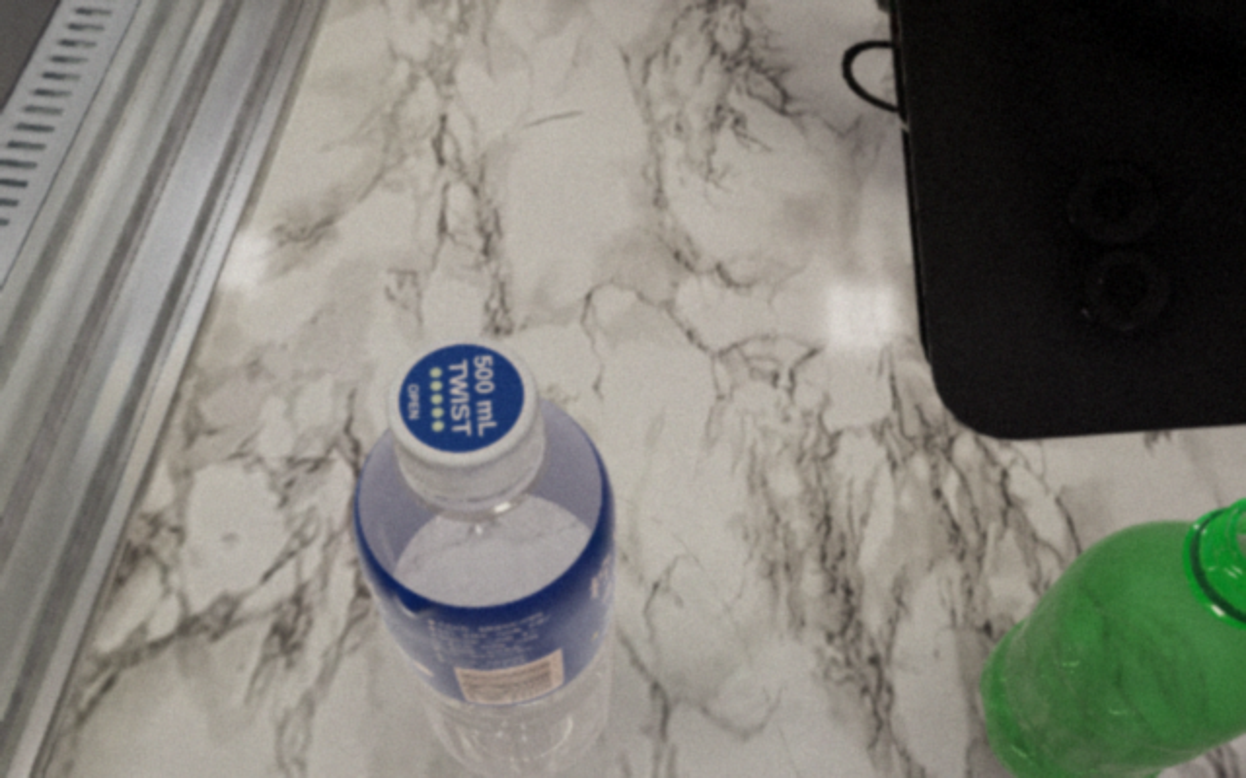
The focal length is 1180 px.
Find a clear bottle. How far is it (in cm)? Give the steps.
Position in the image: (493, 695)
Edges: (383, 620), (616, 572)
Apparent size = √((616 - 383)² + (620 - 572)²) = 238 px
True size ≈ 5.6 cm
Distance from the camera = focal length × true size / apparent size = 1180 × 5.6 / 238 = 27.8 cm
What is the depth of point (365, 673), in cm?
41.5
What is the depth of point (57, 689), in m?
0.416
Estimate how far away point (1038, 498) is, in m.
0.454
